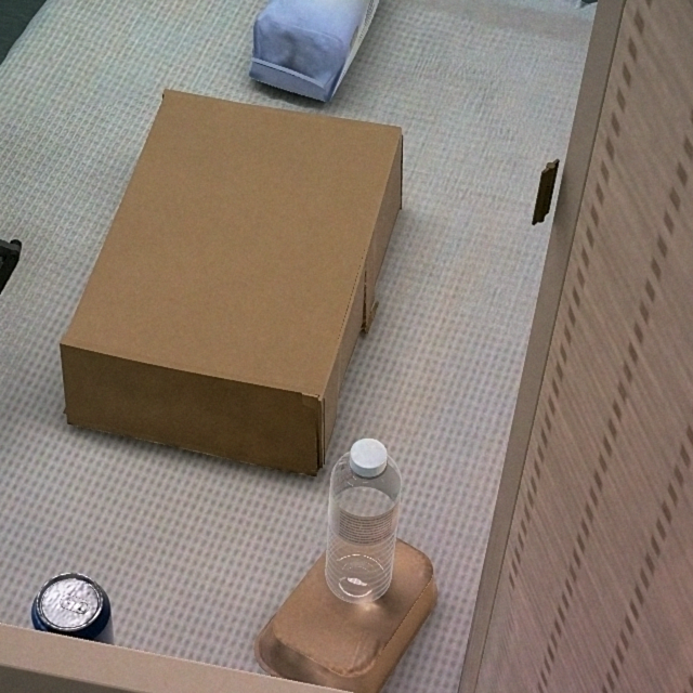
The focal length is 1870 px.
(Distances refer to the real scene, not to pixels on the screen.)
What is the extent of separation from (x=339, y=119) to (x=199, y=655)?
58.3 cm

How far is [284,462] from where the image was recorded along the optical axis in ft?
5.879

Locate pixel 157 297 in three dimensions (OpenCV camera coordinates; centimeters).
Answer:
(-17.9, -4.7, 177.2)

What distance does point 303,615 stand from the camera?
165.2 cm

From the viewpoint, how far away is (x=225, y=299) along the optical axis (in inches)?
69.84

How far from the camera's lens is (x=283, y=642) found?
64.41 inches

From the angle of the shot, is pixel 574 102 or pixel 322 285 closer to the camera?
pixel 322 285

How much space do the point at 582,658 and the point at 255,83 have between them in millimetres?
1109

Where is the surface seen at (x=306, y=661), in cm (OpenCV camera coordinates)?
(-3.5, 27.5, 163.2)

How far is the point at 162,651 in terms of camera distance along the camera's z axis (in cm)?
167.9

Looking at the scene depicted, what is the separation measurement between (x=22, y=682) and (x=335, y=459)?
1.237 metres

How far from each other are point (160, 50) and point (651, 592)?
1285 mm

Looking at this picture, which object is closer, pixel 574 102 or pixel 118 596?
pixel 118 596

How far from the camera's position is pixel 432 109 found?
6.942 ft

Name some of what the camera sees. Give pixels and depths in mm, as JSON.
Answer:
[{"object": "clear water bottle", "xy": [362, 560], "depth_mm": 1592}, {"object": "cardboard box", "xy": [196, 299], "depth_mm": 1772}]

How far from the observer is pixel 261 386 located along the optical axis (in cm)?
171.4

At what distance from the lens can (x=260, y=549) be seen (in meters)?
1.749

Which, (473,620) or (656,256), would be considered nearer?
(656,256)
